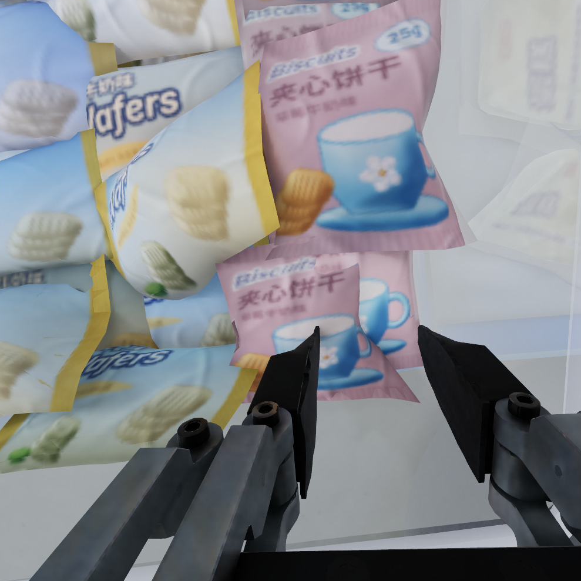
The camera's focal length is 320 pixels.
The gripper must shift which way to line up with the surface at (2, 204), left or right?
Left
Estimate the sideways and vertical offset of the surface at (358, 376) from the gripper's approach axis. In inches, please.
Left 0.1 in / down 0.9 in
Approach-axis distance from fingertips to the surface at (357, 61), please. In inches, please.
0.3 in
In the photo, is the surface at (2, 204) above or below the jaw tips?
Above
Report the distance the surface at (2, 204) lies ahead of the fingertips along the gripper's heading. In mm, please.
23 mm
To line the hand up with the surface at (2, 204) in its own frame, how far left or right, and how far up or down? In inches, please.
Left 6.4 in / up 2.0 in
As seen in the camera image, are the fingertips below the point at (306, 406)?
No
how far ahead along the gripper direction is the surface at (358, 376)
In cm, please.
0.7 cm
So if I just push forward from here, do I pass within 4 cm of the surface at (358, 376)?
Yes
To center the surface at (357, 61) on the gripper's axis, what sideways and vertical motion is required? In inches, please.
Left 0.2 in / up 4.0 in
